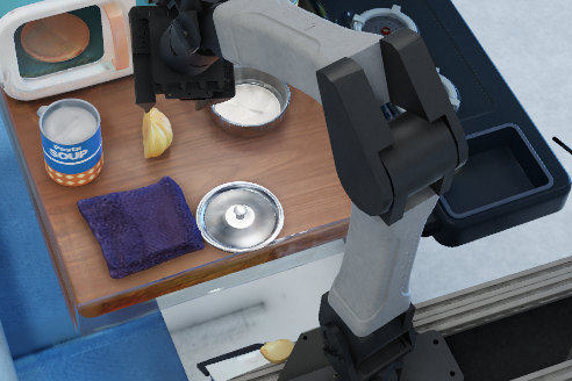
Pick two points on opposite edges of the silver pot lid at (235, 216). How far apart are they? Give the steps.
True span: about 9.7 cm
Endpoints: (199, 228), (279, 202)
Span in pixels = sqrt((279 - 199)^2 + (228 - 202)^2) = 84 px
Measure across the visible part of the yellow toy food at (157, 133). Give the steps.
True span: about 5.5 cm
Endpoints: (157, 109), (157, 155)
Span in pixels = 155 - 109 = 46 px
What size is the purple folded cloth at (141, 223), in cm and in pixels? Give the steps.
True span: about 10.6 cm
Endpoints: (97, 240), (189, 206)
Span in pixels = sqrt((189 - 97)^2 + (240 - 206)^2) = 98 px
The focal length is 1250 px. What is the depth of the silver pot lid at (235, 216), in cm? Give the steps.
Distance from the camera = focal length * true span / span in pixels = 1250 * 9.7 / 84 = 144.3 cm
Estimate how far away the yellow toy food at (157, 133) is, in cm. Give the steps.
Distance from the camera = focal length * true span / span in pixels = 1250 * 5.5 / 46 = 149.5 cm
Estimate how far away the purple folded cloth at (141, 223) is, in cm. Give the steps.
Distance from the camera = focal length * true span / span in pixels = 1250 * 10.6 / 98 = 135.2 cm
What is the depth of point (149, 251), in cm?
136.0
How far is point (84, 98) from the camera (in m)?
1.500
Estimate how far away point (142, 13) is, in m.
1.289
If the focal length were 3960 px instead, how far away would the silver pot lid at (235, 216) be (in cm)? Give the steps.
Distance from the camera = focal length * true span / span in pixels = 3960 * 9.7 / 84 = 457.3 cm
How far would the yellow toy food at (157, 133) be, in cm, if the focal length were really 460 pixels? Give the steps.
Distance from the camera = focal length * true span / span in pixels = 460 * 5.5 / 46 = 55.0 cm
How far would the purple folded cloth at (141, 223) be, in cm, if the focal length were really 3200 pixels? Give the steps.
Distance from the camera = focal length * true span / span in pixels = 3200 * 10.6 / 98 = 346.1 cm
